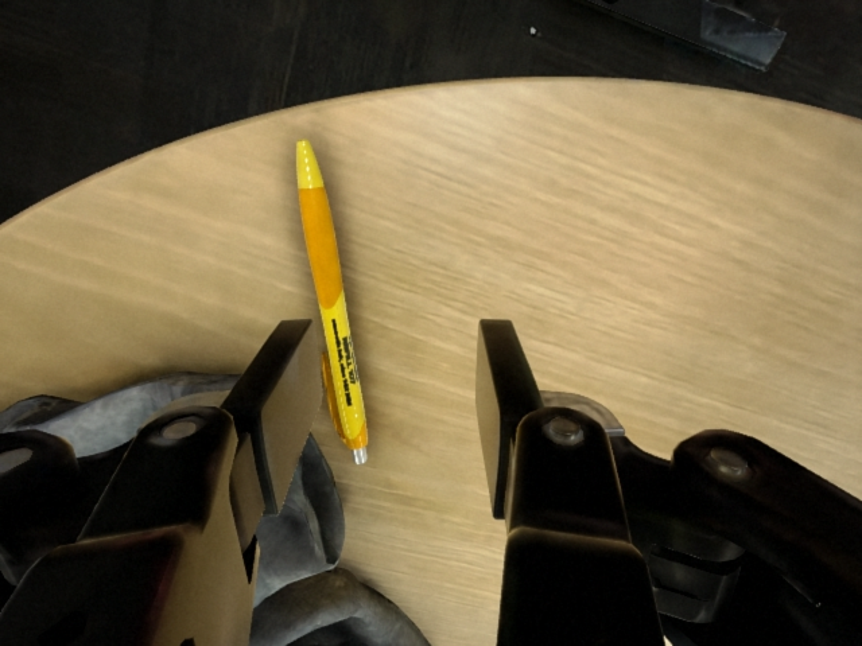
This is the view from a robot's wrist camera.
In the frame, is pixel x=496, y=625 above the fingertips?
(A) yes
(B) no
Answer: B
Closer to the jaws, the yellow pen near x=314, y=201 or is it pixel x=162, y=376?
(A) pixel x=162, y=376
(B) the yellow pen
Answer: B
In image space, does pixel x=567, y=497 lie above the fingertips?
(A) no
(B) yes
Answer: A
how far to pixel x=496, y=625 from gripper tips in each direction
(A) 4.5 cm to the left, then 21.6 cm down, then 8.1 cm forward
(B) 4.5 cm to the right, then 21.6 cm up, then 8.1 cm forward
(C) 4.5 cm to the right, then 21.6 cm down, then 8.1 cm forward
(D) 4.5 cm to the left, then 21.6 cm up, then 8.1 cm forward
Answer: C
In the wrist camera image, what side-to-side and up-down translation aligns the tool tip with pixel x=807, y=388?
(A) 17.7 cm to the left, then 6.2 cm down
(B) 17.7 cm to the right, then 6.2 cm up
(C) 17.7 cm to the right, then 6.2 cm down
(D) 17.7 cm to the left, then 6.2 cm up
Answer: C
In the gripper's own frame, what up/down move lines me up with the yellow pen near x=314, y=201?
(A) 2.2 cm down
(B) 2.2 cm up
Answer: B
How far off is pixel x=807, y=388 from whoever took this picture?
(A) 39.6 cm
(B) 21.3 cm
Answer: B
